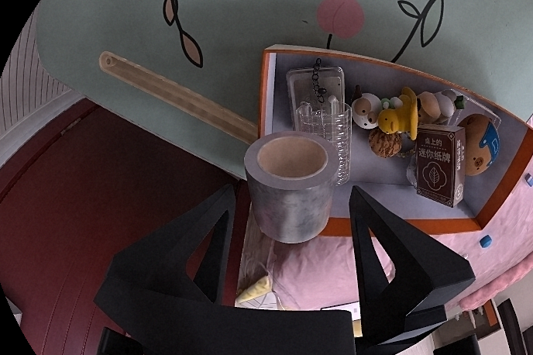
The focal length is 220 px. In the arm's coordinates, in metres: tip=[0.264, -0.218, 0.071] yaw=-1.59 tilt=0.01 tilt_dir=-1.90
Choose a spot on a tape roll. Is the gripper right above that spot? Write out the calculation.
Tape roll: at (280, 170)
Going straight down, the gripper lands at: (292, 176)
Gap right in the image ≈ -0.007 m
Gap up in the image ≈ 0.005 m
Image right, in the arm's axes = (cos(yaw), sin(yaw)) = (cos(-1.59), sin(-1.59)) = (-0.019, -1.000)
Image up, in the arm's axes = (-sin(yaw), cos(yaw)) = (1.000, -0.019)
Move = gap right · image right + gap up · image up = -0.007 · (-0.019, -1.000) + 0.005 · (1.000, -0.019) = (0.005, 0.007) m
Target = tip + move = (0.264, -0.218) + (0.005, 0.007) = (0.269, -0.211) m
Distance to move = √(0.005² + 0.007²) = 0.009 m
Lined up (within 0.02 m)? 0.009 < 0.02, so yes
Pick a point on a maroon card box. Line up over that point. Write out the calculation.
Maroon card box: at (438, 143)
Going straight down, the gripper lands at: (292, 176)
Gap right in the image ≈ 0.110 m
Gap up in the image ≈ 0.018 m
Image right, in the arm's axes = (cos(yaw), sin(yaw)) = (cos(-1.59), sin(-1.59)) = (-0.019, -1.000)
Image up, in the arm's axes = (-sin(yaw), cos(yaw)) = (1.000, -0.019)
Move = gap right · image right + gap up · image up = 0.110 · (-0.019, -1.000) + 0.018 · (1.000, -0.019) = (0.016, -0.110) m
Target = tip + move = (0.264, -0.218) + (0.016, -0.110) = (0.280, -0.328) m
Distance to move = √(0.016² + (-0.110)²) = 0.111 m
Lined up before the move (within 0.02 m)? 0.111 ≥ 0.02, so no
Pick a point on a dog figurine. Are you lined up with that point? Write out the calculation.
Dog figurine: at (375, 109)
Going straight down, the gripper lands at: (292, 176)
Gap right in the image ≈ 0.060 m
Gap up in the image ≈ 0.030 m
Image right, in the arm's axes = (cos(yaw), sin(yaw)) = (cos(-1.59), sin(-1.59)) = (-0.019, -1.000)
Image up, in the arm's axes = (-sin(yaw), cos(yaw)) = (1.000, -0.019)
Move = gap right · image right + gap up · image up = 0.060 · (-0.019, -1.000) + 0.030 · (1.000, -0.019) = (0.029, -0.061) m
Target = tip + move = (0.264, -0.218) + (0.029, -0.061) = (0.293, -0.279) m
Distance to move = √(0.029² + (-0.061)²) = 0.068 m
Lined up (within 0.02 m)? 0.068 ≥ 0.02, so no
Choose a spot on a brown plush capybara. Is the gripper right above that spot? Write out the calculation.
Brown plush capybara: at (480, 134)
Going straight down, the gripper lands at: (292, 176)
Gap right in the image ≈ 0.144 m
Gap up in the image ≈ 0.034 m
Image right, in the arm's axes = (cos(yaw), sin(yaw)) = (cos(-1.59), sin(-1.59)) = (-0.019, -1.000)
Image up, in the arm's axes = (-sin(yaw), cos(yaw)) = (1.000, -0.019)
Move = gap right · image right + gap up · image up = 0.144 · (-0.019, -1.000) + 0.034 · (1.000, -0.019) = (0.031, -0.145) m
Target = tip + move = (0.264, -0.218) + (0.031, -0.145) = (0.295, -0.363) m
Distance to move = √(0.031² + (-0.145)²) = 0.148 m
Lined up (within 0.02 m)? 0.148 ≥ 0.02, so no
